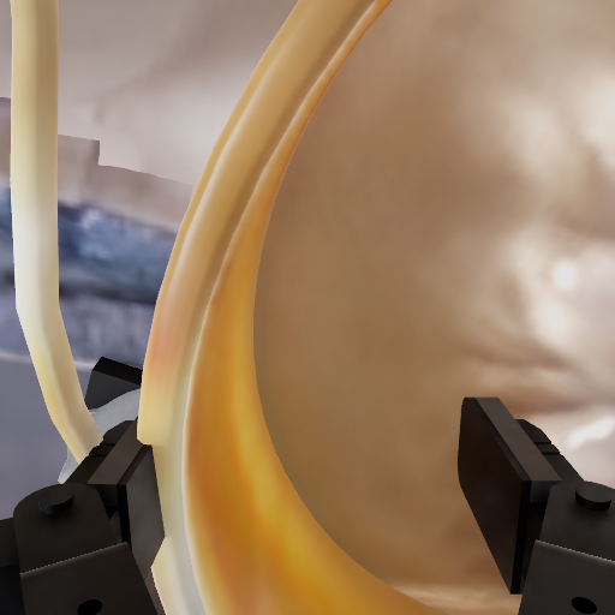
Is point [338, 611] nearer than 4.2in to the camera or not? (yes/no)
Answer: no
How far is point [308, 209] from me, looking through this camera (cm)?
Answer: It's about 17.1cm away.
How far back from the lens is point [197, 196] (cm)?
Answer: About 9.1cm.
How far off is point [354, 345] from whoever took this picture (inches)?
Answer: Roughly 7.2in.
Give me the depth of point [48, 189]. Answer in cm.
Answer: Looks like 8.3cm.
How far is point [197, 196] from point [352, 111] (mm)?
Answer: Close to 82mm.
